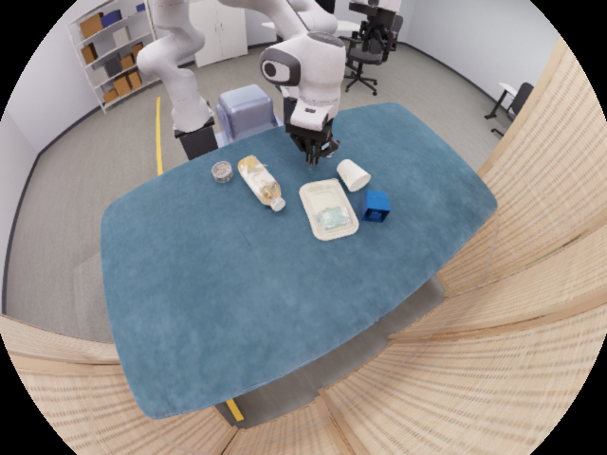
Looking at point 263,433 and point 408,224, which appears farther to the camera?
point 263,433

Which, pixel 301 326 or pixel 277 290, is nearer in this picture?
pixel 301 326

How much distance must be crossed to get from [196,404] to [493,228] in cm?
125.0

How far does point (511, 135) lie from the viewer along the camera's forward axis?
0.519 m

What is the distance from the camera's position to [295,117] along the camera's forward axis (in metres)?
0.393

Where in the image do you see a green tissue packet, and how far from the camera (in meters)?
(340,217), 0.557 meters

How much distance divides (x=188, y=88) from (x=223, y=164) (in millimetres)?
336

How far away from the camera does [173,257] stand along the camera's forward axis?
506mm

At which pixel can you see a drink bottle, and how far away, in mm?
(266,195), 545 mm

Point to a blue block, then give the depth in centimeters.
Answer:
[373,205], 53.2 centimeters

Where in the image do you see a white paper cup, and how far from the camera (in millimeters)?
(347,173), 597 millimeters

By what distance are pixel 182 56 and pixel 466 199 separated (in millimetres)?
1100

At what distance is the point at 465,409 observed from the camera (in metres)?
0.240

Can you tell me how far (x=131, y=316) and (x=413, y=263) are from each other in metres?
0.756

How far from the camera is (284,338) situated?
434mm

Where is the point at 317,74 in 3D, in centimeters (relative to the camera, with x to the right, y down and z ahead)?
(2.5, -27.7, 33.4)

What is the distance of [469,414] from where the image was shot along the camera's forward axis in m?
0.217

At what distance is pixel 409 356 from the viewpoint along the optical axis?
0.706 m

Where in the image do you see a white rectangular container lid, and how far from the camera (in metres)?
[313, 204], 0.598 metres

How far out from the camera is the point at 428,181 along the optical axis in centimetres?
67.2

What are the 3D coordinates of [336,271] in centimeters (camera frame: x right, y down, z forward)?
(7.7, 10.4, 51.3)

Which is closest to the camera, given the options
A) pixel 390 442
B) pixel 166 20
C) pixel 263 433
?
pixel 390 442
